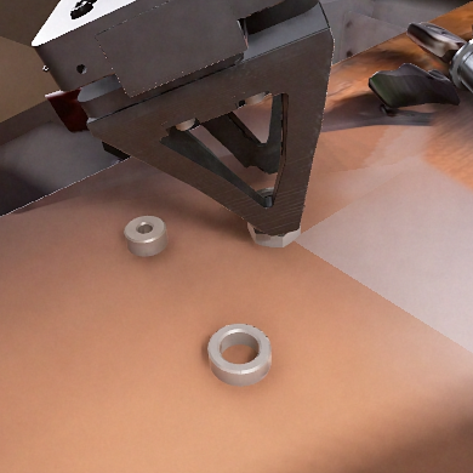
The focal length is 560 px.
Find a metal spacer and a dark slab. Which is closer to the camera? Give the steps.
Metal spacer: pixel (223, 368), depth ≈ 16.8 cm
Dark slab: pixel (437, 90), depth ≈ 27.9 cm
Comparison: 16.8 < 27.9
Answer: metal spacer
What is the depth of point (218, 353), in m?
0.17
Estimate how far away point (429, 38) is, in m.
0.31
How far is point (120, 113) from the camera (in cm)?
15.1
